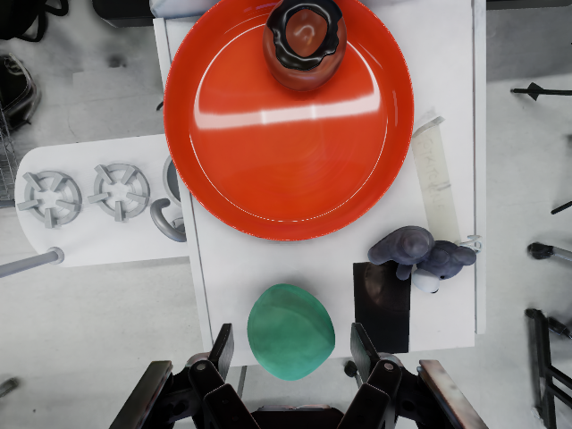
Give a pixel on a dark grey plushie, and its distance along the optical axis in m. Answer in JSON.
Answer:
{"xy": [431, 258], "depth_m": 0.176}

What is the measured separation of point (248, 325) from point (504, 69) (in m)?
1.366

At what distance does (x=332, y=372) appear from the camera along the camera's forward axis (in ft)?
3.661

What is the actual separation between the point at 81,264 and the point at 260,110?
26.74 inches

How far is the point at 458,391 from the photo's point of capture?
0.334ft

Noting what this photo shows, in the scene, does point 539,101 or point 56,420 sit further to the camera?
point 56,420

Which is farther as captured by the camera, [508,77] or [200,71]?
[508,77]

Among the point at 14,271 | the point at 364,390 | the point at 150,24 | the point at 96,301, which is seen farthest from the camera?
the point at 96,301

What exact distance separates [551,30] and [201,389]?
158.2 centimetres

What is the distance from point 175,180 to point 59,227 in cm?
30.9

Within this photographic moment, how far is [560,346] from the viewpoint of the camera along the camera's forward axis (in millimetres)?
1091

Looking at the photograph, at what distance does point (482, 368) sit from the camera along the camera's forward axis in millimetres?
1108

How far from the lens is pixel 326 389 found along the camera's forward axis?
1.127 meters

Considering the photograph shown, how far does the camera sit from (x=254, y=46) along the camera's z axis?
0.184m

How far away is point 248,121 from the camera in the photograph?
19.0cm

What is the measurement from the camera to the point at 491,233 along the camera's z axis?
1031 mm

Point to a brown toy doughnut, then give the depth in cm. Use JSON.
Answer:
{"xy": [317, 50], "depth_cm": 15.7}

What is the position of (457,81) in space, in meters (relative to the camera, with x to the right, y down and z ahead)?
(0.136, -0.106, 0.189)

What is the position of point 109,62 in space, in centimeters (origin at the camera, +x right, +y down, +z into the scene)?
(-71.5, -61.7, 96.0)

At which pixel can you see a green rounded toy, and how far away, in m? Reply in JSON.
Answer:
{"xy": [298, 340], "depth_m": 0.157}
